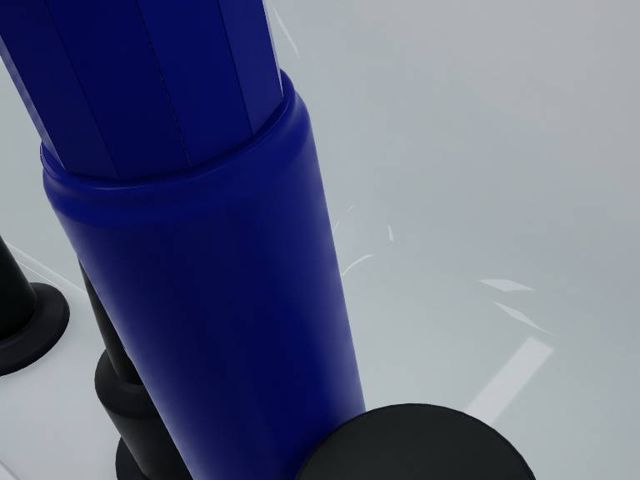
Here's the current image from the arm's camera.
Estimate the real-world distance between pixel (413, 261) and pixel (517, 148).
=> 218mm.
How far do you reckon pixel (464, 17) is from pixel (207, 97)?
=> 791mm.
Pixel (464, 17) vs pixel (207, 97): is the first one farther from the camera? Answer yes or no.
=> Yes.
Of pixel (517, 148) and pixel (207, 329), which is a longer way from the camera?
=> Pixel (517, 148).
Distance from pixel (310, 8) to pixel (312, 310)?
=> 904mm.
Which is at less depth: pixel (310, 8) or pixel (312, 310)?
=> Pixel (312, 310).
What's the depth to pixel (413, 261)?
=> 971mm.
